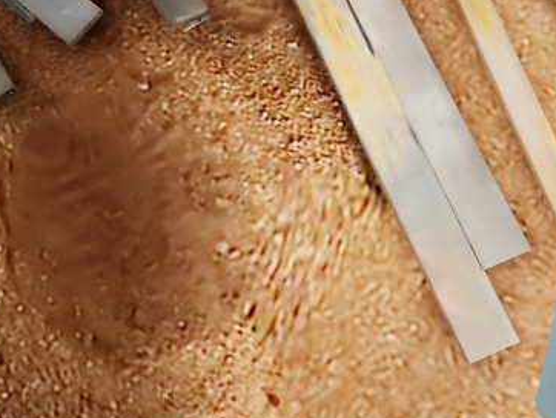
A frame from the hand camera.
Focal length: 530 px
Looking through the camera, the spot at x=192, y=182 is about 34.0 centimeters away.
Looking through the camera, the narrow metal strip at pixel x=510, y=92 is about 35.9 centimeters away.
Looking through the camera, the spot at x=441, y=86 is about 35.7 centimeters away.
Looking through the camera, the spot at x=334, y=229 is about 34.1 centimeters away.
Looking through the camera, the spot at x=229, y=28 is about 36.6 centimeters away.
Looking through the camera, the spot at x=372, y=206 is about 34.6 centimeters away.
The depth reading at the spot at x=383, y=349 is 32.7 centimeters.
